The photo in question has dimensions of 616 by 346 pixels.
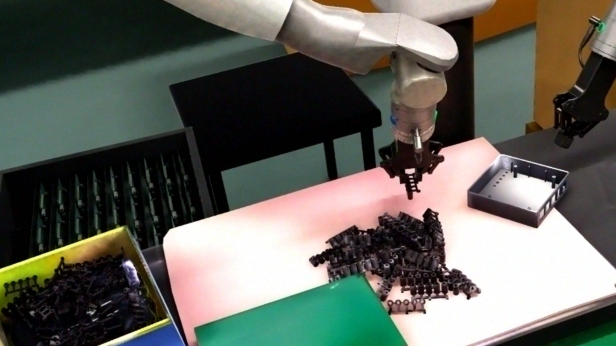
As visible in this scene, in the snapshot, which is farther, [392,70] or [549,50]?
[549,50]

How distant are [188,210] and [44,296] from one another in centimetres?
72.0

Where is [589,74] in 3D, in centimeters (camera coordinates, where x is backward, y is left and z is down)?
(-108.3, -39.6, -13.9)

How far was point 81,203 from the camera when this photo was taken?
1644 mm

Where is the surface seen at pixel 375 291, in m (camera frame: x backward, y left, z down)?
(-1.011, -0.088, 0.154)

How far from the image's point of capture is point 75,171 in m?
1.74

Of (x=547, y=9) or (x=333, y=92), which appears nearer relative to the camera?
(x=547, y=9)

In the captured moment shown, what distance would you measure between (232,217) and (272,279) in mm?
164

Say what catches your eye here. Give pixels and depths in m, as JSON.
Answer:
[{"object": "green slab", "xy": [254, 343], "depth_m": 0.929}]

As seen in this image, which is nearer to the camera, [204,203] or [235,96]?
[204,203]

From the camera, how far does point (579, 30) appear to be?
1599mm

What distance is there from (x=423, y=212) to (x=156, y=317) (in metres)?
0.41

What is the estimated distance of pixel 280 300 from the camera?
3.231 ft

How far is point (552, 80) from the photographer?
5.789 ft

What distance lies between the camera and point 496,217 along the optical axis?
3.617 ft

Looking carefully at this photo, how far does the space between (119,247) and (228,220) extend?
0.559 ft

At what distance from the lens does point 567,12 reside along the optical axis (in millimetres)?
1627

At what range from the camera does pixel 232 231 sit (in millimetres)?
1156
